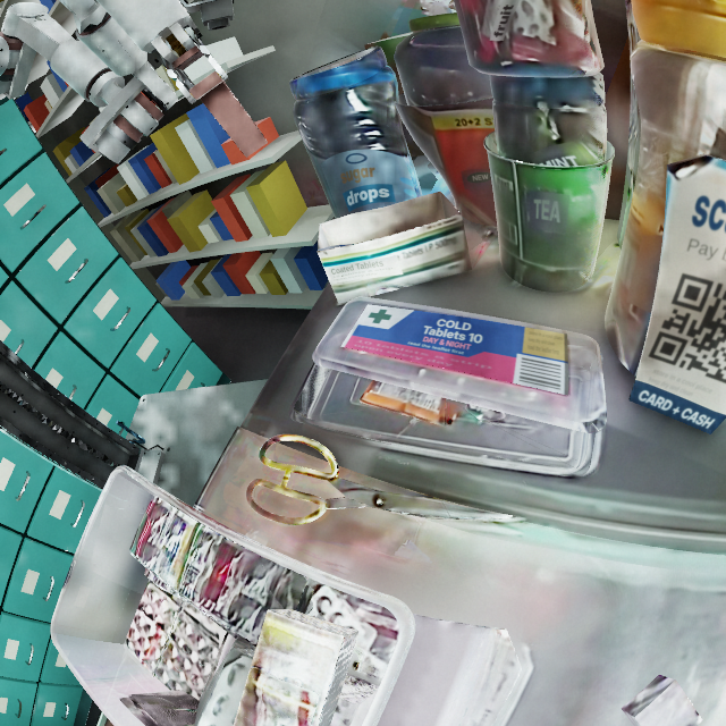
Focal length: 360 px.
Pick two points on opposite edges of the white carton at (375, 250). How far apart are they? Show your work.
Physical span ≈ 14.3 cm
Edge pixels: (322, 265), (463, 228)
Span in pixels = √((463 - 322)² + (265 - 228)²) = 146 px
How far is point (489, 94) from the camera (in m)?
0.269
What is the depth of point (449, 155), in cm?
32.7
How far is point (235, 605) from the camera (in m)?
0.168
